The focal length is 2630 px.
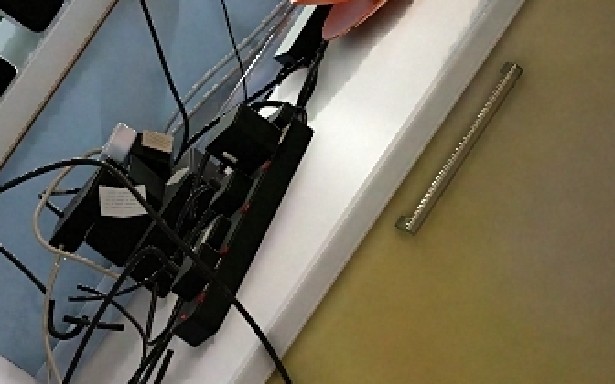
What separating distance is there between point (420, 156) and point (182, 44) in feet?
1.99

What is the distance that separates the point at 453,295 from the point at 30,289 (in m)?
0.69

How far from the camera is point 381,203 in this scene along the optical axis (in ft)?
7.94

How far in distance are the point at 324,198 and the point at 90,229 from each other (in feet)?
1.32

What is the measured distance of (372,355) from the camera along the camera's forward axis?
243.9 cm

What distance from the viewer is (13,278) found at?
296.6 centimetres

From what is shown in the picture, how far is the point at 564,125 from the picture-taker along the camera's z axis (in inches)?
96.68

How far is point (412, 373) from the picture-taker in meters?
2.45

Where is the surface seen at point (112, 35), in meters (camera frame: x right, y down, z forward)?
(-0.218, -0.175, 2.955)

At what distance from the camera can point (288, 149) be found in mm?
2663

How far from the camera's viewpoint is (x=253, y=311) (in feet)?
8.14

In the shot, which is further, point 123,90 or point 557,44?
point 123,90

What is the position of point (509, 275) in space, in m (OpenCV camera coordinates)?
(0.189, 0.078, 2.457)

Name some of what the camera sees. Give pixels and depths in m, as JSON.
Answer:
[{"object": "black power strip", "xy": [271, 143], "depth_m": 2.648}]

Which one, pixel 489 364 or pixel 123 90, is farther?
pixel 123 90

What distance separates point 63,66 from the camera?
293.7 centimetres

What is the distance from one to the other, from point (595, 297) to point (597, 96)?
0.19 metres

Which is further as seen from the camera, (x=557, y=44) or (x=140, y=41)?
(x=140, y=41)
